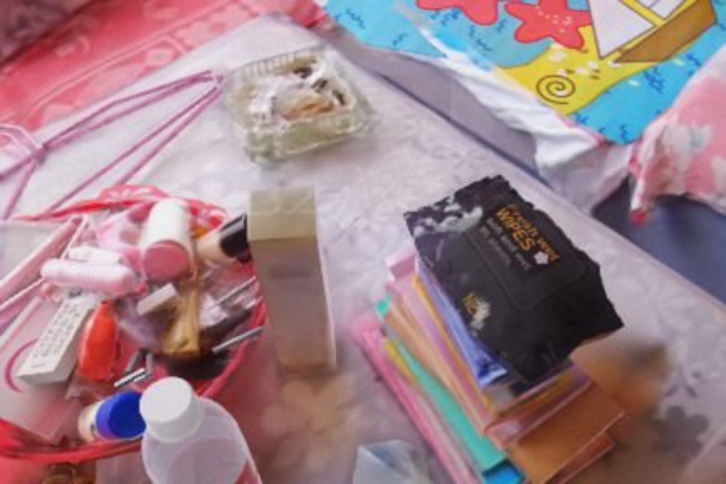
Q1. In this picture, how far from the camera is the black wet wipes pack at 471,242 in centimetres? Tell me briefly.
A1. That's 59.4 cm.

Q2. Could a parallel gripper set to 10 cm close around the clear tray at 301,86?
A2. nope

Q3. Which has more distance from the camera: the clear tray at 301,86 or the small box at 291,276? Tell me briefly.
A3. I'd go with the clear tray.

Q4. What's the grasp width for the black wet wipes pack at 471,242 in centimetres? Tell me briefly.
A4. 11.1 cm

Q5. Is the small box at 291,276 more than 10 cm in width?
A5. nope

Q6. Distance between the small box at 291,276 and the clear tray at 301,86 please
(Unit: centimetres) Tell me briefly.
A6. Looks like 41.8 cm.

